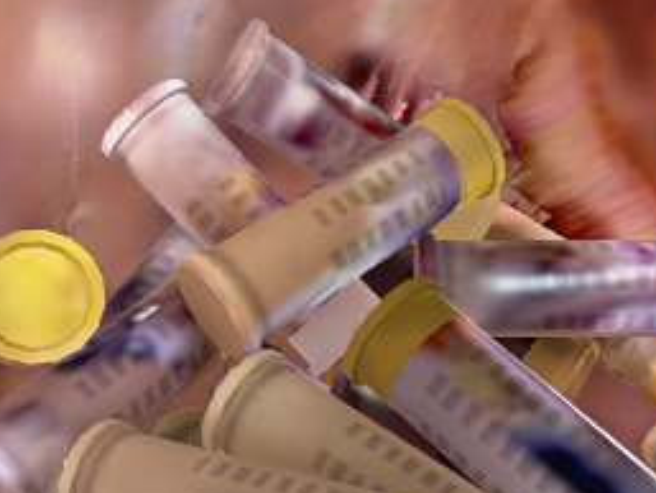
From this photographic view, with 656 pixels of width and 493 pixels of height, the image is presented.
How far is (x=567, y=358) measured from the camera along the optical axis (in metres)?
0.22

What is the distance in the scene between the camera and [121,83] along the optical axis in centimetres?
24.0

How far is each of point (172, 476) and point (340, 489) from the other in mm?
29

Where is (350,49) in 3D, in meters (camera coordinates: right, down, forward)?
(0.006, -0.047, 0.259)

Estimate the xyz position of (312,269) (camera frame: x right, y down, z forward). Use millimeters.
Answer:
(-3, 4, 202)

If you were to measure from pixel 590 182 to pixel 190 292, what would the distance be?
10.0 cm

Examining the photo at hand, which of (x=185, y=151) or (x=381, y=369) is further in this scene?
(x=185, y=151)

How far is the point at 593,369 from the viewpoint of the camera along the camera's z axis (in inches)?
9.67

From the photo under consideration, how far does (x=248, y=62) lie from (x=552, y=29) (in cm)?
7.0

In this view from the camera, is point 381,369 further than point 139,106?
No

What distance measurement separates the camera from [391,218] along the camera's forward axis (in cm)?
21.0

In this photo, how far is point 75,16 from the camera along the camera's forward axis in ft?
0.72

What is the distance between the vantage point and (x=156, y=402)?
0.674 feet

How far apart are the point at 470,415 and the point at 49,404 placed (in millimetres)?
76

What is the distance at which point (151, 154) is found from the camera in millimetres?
225

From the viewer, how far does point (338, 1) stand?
0.819 ft

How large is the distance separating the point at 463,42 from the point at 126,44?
0.256 feet

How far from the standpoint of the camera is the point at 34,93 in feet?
0.74

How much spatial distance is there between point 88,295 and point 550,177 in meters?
0.12

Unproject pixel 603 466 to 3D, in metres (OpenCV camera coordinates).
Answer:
(0.043, 0.034, 0.163)
